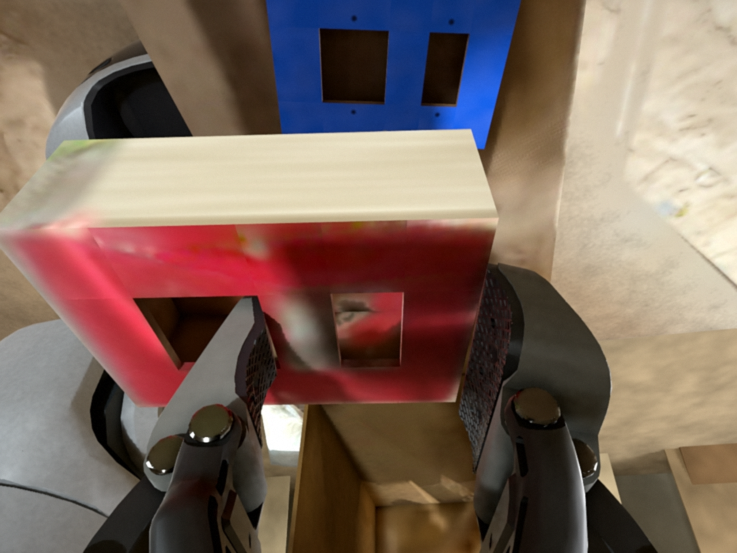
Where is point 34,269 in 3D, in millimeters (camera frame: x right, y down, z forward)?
(-79, -2, 106)

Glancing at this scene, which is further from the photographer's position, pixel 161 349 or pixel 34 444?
pixel 34 444

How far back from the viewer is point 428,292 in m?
0.113

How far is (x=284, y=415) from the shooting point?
1.863 metres

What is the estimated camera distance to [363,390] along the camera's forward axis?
149 mm

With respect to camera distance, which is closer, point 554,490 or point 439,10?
point 554,490

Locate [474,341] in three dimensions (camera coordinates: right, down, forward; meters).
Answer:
(0.028, 0.017, 0.116)

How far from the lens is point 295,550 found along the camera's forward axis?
407 millimetres

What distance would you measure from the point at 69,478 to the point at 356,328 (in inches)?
14.27

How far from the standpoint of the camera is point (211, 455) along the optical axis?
79 millimetres

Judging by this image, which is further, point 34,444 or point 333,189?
point 34,444

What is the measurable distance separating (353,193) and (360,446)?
1.909 feet

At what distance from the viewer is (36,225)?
0.098m

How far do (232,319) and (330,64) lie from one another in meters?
0.186

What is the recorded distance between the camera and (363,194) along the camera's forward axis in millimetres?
102

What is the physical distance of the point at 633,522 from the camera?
8.3cm

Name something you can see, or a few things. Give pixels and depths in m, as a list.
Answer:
- red block (135, 266): 0.106 m

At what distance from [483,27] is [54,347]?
1.583 feet
